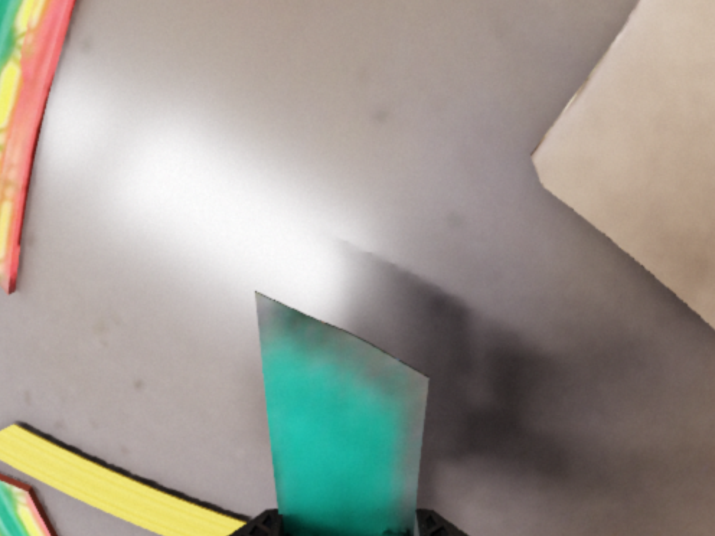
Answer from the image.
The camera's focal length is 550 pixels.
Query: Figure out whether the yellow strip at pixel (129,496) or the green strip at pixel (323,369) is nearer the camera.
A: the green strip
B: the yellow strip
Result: A
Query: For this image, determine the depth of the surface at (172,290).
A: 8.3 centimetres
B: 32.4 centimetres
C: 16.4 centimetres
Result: C
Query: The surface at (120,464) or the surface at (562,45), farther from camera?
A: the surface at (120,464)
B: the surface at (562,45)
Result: A
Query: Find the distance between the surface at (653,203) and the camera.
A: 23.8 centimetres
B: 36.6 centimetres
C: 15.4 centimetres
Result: C
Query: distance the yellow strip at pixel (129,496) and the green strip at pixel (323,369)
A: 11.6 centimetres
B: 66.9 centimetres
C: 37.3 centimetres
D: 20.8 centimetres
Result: A
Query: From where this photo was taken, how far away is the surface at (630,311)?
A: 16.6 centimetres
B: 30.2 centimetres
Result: A
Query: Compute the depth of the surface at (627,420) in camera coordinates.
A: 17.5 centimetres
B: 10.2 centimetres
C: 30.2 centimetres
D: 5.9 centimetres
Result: A
